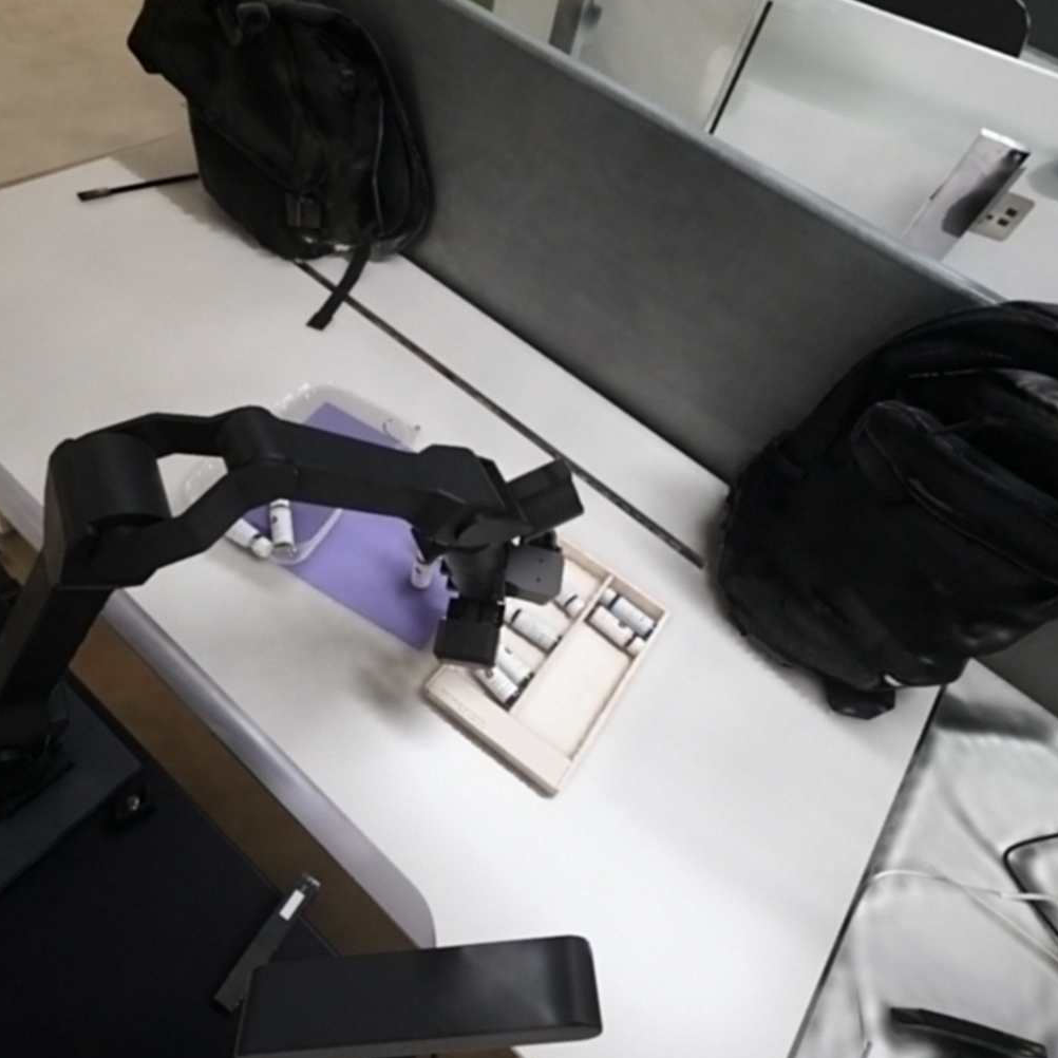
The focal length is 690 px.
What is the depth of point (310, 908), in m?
1.271
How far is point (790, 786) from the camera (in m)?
0.806
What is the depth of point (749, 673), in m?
0.882
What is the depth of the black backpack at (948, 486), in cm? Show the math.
Physical size: about 36.3 cm
Endpoints: (876, 346), (1025, 636)
Apparent size = sqrt((1025 - 876)^2 + (636 - 346)^2) = 326 px
Depth = focal length * physical size / apparent size = 690 * 36.3 / 326 = 76.8 cm
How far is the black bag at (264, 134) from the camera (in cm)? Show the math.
Physical size: about 49.5 cm
Endpoints: (141, 66), (423, 222)
Apparent size = sqrt((423 - 141)^2 + (222 - 66)^2) = 322 px
Depth = focal length * physical size / apparent size = 690 * 49.5 / 322 = 106.1 cm
